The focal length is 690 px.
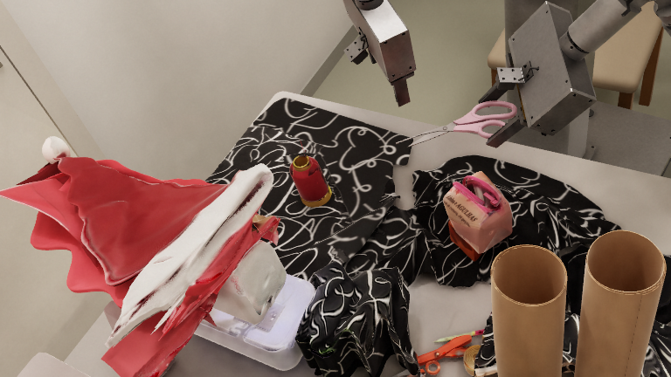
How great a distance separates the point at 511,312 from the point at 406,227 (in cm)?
52.8

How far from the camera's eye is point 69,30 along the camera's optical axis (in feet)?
5.56

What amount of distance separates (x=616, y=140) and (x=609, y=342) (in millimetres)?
1190

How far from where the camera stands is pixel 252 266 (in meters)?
0.93

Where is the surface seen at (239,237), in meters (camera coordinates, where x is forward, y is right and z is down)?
(0.898, -0.125, 0.065)

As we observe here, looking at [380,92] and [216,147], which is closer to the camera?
[216,147]

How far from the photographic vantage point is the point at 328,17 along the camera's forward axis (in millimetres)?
2722

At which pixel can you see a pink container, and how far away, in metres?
[475,210], 1.054 metres

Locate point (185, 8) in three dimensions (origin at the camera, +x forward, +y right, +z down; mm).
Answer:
(2024, -441, -531)

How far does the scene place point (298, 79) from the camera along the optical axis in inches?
104.31

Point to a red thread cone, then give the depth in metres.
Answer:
(309, 175), 1.236 metres

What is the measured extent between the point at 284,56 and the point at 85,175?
1648 mm

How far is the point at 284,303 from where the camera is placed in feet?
3.50

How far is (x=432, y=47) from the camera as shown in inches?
110.00

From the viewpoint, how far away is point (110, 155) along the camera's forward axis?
191.6 cm

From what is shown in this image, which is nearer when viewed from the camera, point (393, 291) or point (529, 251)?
point (529, 251)

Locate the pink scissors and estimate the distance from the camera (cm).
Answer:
(460, 126), 104.1 cm

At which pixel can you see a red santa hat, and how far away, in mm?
(146, 244), 886 mm

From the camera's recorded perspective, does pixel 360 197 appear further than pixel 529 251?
Yes

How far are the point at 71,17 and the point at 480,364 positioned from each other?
1301mm

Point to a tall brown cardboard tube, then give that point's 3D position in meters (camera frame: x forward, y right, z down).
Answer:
(623, 303), at (0.631, 0.264, 0.106)

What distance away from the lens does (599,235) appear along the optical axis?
3.679 ft
